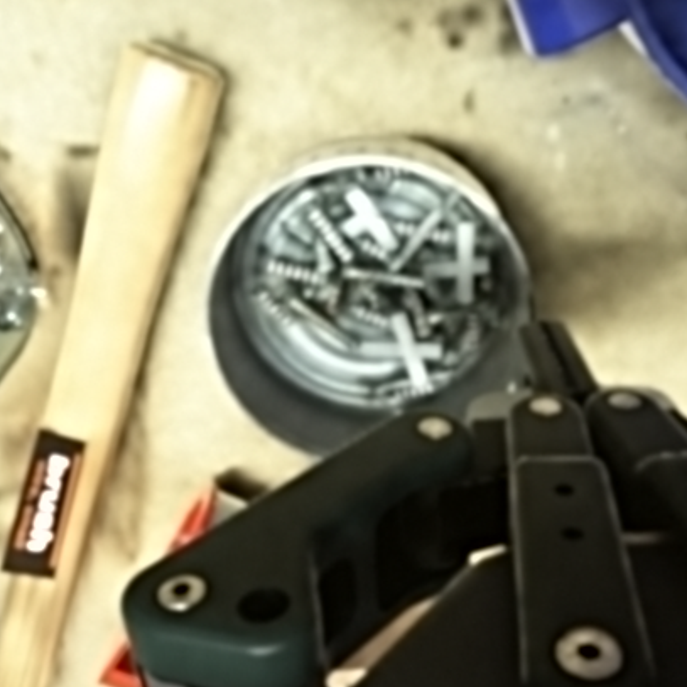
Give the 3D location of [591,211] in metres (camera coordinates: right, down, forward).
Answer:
(0.069, -0.036, 0.221)

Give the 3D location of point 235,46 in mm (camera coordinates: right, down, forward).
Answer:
(-27, -74, 209)

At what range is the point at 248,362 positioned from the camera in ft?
0.75

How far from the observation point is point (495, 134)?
214mm

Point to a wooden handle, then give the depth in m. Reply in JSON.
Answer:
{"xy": [64, 495], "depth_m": 0.245}

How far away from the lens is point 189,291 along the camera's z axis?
236 millimetres

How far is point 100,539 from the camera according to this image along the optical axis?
0.27 meters

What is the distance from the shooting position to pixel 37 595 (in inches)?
10.35

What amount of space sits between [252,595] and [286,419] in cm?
13.4

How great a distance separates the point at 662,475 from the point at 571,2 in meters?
0.11

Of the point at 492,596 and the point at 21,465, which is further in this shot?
the point at 21,465

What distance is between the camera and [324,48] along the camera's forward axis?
20.8 cm

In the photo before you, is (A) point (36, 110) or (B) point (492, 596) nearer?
(B) point (492, 596)

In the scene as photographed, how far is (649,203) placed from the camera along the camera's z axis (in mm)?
220

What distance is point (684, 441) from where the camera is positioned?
11.1 cm

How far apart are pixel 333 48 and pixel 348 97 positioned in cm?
1.2

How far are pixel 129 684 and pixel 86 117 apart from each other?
0.578ft
